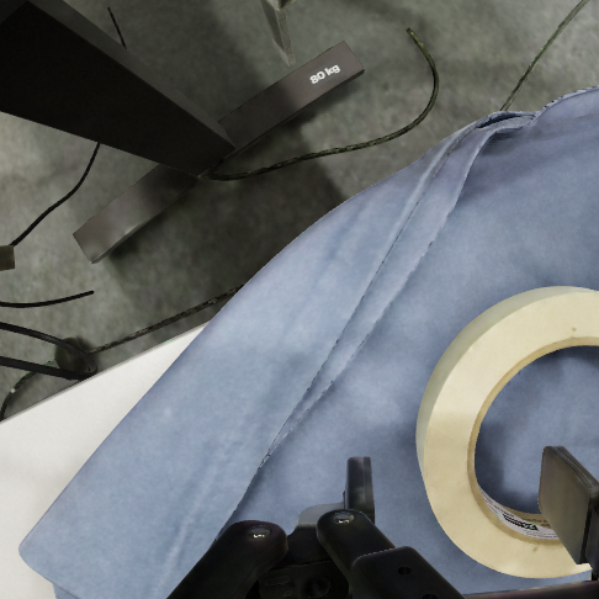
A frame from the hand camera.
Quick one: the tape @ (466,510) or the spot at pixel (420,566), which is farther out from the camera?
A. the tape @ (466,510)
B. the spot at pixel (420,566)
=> A. the tape @ (466,510)
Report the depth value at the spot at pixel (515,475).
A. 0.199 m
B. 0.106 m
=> A. 0.199 m
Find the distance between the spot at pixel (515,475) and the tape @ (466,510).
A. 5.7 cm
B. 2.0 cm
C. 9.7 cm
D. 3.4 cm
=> D. 3.4 cm
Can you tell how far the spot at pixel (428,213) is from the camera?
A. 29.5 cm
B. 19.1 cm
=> B. 19.1 cm
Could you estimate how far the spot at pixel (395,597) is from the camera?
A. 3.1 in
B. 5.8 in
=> A. 3.1 in
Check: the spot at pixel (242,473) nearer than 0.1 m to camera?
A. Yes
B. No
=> B. No
